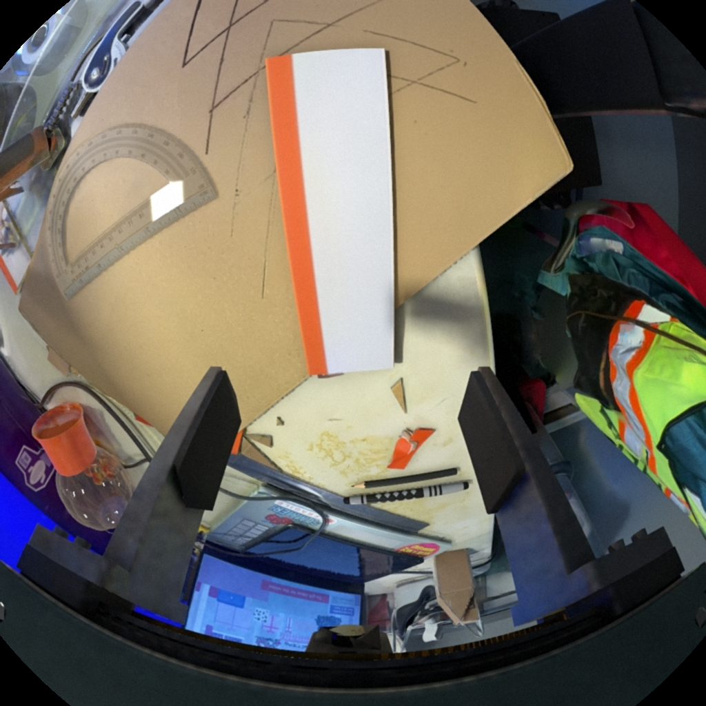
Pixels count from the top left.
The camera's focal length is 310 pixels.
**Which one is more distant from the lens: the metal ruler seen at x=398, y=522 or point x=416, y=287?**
The metal ruler seen at x=398, y=522, I'd say.

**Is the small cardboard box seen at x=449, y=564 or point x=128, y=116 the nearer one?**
It looks like point x=128, y=116 is nearer.

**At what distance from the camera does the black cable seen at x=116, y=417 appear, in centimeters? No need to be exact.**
The depth is 23 cm.

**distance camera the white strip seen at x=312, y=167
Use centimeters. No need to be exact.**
The depth is 14 cm.

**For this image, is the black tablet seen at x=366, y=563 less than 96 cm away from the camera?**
yes

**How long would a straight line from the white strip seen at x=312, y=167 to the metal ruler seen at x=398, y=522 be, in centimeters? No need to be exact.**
It comes to 39 cm.

